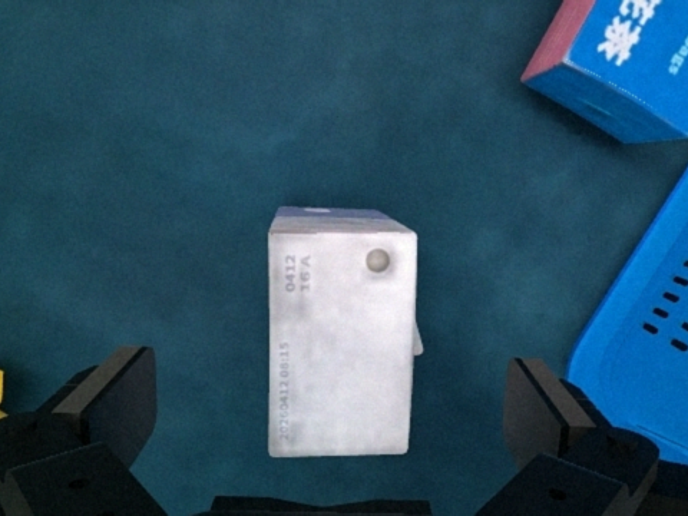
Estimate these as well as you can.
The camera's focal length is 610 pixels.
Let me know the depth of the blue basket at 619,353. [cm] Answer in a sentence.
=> In camera coordinates, the blue basket at 619,353 has a depth of 25.0 centimetres.
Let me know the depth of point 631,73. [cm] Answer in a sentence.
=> In camera coordinates, point 631,73 has a depth of 19.5 centimetres.
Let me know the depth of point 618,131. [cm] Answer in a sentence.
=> In camera coordinates, point 618,131 has a depth of 23.5 centimetres.
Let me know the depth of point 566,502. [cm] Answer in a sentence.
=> In camera coordinates, point 566,502 has a depth of 7.7 centimetres.
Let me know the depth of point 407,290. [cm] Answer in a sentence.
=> In camera coordinates, point 407,290 has a depth of 16.7 centimetres.
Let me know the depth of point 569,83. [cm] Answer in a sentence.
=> In camera coordinates, point 569,83 has a depth of 21.2 centimetres.
